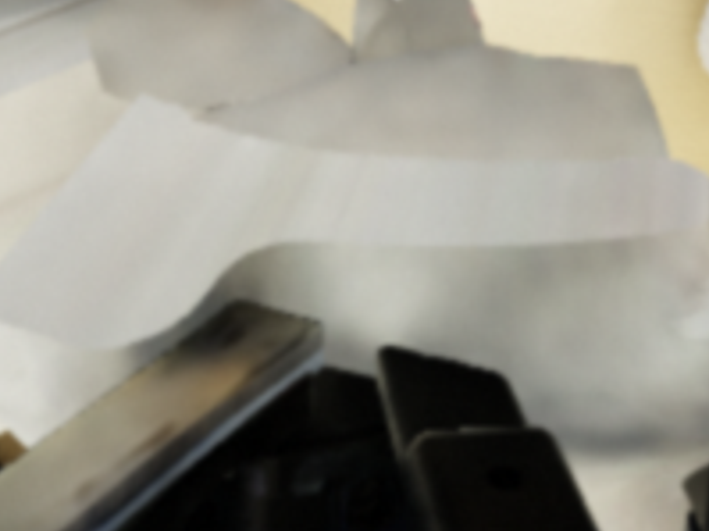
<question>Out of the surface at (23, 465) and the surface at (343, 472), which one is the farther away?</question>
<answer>surface at (343, 472)</answer>
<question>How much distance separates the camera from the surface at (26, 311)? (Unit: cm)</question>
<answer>12.6</answer>
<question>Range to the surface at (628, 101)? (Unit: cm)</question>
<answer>19.7</answer>
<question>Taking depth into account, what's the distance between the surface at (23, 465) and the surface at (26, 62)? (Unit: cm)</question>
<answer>8.6</answer>
